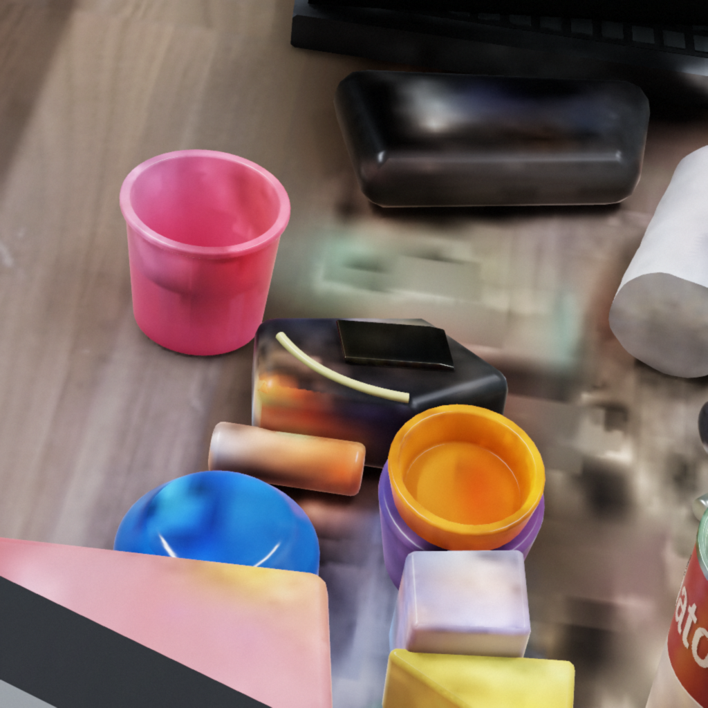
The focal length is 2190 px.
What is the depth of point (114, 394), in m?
0.836
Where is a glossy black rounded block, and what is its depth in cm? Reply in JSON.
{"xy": [500, 121], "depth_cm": 93.7}
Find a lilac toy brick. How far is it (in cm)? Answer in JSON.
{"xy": [470, 617], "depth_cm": 70.9}
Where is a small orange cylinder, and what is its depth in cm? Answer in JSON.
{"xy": [272, 464], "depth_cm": 79.4}
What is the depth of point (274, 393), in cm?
79.1
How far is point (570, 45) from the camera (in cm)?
100.9
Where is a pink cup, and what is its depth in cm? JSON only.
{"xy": [209, 305], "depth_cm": 83.7}
